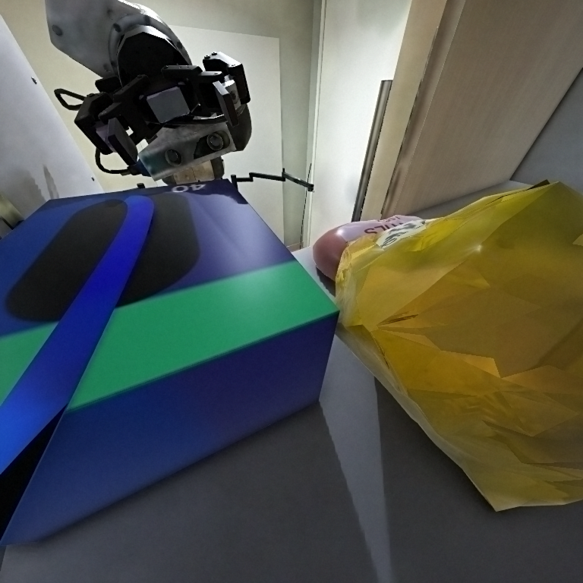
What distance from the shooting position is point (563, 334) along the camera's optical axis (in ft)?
0.157

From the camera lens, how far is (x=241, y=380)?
0.241ft

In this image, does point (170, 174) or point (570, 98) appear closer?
point (170, 174)

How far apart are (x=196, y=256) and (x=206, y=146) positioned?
0.990 feet

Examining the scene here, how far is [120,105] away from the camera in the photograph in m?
0.180

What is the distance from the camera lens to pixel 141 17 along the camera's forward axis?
8.59 inches

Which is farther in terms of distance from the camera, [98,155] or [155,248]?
[98,155]

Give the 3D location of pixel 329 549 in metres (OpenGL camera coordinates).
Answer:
(0.016, -0.106, -0.086)

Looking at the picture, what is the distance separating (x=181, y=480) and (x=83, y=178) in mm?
456

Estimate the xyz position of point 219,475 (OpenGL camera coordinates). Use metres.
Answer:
(-0.036, -0.090, -0.103)

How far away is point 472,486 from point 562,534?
3.2 cm

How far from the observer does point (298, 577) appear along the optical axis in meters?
0.081

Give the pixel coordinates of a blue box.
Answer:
(232,335)

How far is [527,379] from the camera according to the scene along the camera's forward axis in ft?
0.149

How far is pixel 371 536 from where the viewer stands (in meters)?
0.089

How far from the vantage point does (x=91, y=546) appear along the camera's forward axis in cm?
8.6

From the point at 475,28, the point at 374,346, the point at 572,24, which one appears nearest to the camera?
the point at 374,346

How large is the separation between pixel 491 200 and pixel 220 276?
0.104 m
